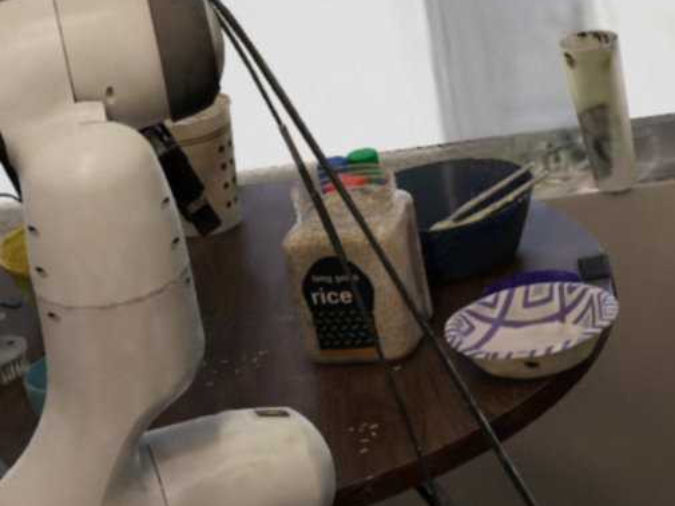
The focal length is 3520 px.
Q1. Is pixel x=439, y=186 more than 7.2 m from where the picture was taken?
A1. nope

Q2. Okay, how far behind the patterned paper bowl at x=566, y=321 does the tall cup at x=611, y=170 sit?
A2. ~0.84 m

Q3. Given pixel x=193, y=139 and pixel x=103, y=255, return the one farther from the camera.
A3. pixel x=193, y=139

Q4. Which is nearer to the camera, would you say: pixel x=619, y=363 or the scrub brush at x=7, y=357?
A4. the scrub brush at x=7, y=357

Q5. How much distance separates the camera from pixel x=457, y=430?
A5. ~2.87 m

Q6. dist the patterned paper bowl at x=566, y=321 to pixel x=439, y=186?
A6. ~0.30 m

Q7. Tell me the distance from the viewpoint to pixel x=616, y=353.
A7. ~3.95 m

Q8. distance the tall cup at x=611, y=170 and the scrub brush at x=7, y=357
A8. ~0.95 m

